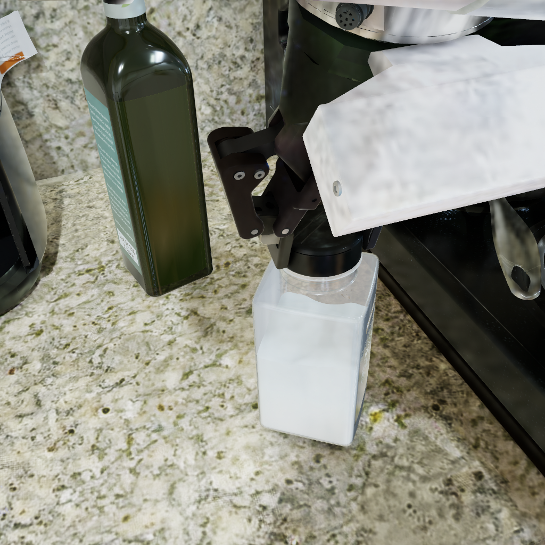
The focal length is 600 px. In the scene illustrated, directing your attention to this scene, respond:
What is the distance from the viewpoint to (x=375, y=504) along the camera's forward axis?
1.360 feet

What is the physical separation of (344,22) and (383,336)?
1.231 feet

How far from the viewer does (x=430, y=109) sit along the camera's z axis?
188 millimetres

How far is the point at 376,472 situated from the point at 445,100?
31.5 centimetres

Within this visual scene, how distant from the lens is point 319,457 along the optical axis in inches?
17.46

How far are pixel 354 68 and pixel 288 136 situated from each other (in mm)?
55

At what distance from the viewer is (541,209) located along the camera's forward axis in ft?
1.96

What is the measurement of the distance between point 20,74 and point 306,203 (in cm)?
51.0

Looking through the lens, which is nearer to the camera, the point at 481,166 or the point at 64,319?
the point at 481,166

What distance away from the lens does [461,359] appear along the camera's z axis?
50.2 cm

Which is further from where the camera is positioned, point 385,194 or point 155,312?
point 155,312

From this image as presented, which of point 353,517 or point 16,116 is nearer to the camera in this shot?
point 353,517

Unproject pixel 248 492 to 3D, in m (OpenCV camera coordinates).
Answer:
(-0.017, 0.155, 0.424)

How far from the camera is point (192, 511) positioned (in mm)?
413

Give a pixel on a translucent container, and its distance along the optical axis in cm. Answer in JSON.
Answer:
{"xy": [318, 343], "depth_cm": 38.4}

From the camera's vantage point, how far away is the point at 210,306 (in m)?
0.57

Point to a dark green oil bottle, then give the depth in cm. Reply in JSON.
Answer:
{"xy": [168, 182], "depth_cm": 51.6}

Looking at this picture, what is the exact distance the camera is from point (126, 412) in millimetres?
478

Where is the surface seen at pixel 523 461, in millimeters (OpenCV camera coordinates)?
(183, 137, 438)
